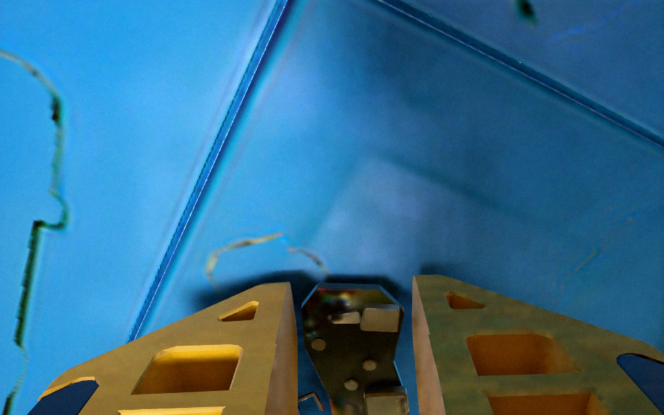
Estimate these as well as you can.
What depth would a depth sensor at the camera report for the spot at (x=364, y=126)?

8.0 centimetres

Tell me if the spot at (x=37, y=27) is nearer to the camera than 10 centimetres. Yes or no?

Yes

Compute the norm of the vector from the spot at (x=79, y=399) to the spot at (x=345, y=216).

4.5 centimetres

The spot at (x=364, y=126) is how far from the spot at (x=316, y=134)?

0.7 centimetres

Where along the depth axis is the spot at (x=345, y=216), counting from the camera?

9.0 centimetres

